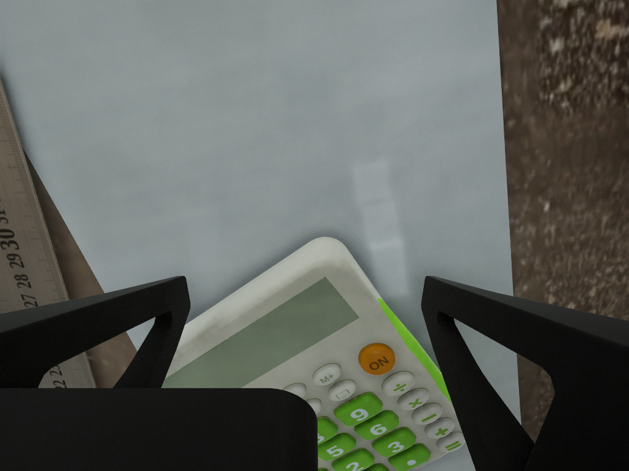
(1) I want to touch the spot at pixel (474, 93). How should I move, in my own frame?
a. left by 6 cm / down by 7 cm / forward by 3 cm b. right by 6 cm / down by 7 cm / forward by 3 cm c. left by 6 cm / up by 7 cm / forward by 3 cm d. right by 6 cm / up by 7 cm / forward by 3 cm
Solution: d
(2) Which way is the spot at pixel (70, 131), left or right of the gripper jaws?
a. right b. left
Solution: b
(3) Which direction and how far sideways to align the fingertips with the spot at pixel (24, 132)?
a. left by 11 cm b. right by 11 cm
Solution: a
